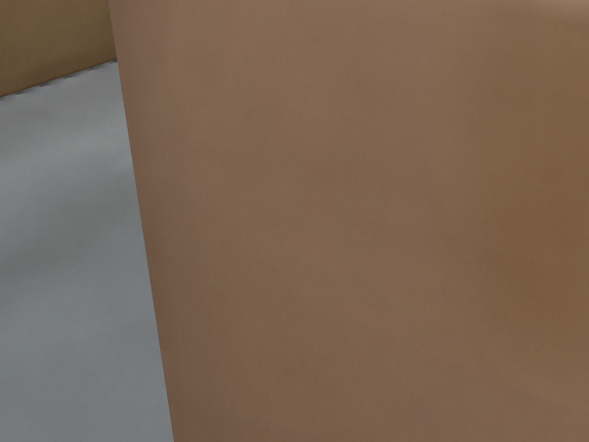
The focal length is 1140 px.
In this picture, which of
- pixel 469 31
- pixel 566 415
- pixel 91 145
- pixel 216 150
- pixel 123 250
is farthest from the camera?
pixel 91 145

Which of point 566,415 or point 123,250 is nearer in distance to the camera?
point 566,415

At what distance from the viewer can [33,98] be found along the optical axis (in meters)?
0.939

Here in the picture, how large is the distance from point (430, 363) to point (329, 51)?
0.103 meters

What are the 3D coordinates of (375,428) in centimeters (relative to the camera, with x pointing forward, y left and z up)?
(38.0, -2.7, -6.9)

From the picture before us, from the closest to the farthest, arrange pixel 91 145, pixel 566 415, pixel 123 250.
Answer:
pixel 566 415 < pixel 123 250 < pixel 91 145

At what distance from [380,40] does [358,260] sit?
7.6 centimetres

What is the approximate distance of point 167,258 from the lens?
0.399m

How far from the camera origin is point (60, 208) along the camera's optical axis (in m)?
0.781

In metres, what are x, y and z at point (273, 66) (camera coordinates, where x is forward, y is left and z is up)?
(0.329, 0.006, 0.045)

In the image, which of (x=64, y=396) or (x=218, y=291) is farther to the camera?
(x=64, y=396)

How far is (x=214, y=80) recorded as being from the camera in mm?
346

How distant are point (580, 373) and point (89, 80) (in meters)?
0.711

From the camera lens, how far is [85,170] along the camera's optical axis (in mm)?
826

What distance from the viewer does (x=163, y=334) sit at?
421 millimetres

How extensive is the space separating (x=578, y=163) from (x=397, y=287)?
0.080m

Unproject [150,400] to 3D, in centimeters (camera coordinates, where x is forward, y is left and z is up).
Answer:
(60.3, 7.6, -9.5)

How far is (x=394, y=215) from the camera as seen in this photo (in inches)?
13.02

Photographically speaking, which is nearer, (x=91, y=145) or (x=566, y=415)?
(x=566, y=415)

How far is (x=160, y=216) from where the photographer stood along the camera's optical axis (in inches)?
15.39

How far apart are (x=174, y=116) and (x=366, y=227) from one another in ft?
0.242

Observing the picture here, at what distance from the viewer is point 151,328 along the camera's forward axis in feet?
2.157

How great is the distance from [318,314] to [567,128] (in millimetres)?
119
